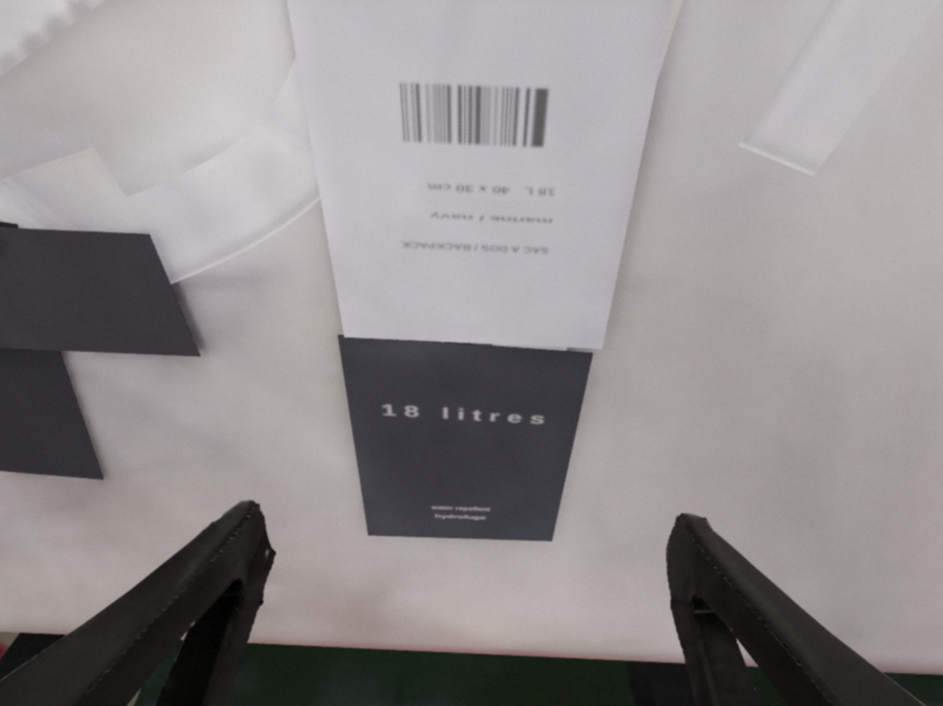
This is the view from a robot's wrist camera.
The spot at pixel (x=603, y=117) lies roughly nine centimetres from the fingertips.
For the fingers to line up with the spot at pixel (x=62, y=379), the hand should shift thirteen centimetres left.
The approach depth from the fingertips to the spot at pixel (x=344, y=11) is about five centimetres.
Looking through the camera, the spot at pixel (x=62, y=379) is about fifteen centimetres away.
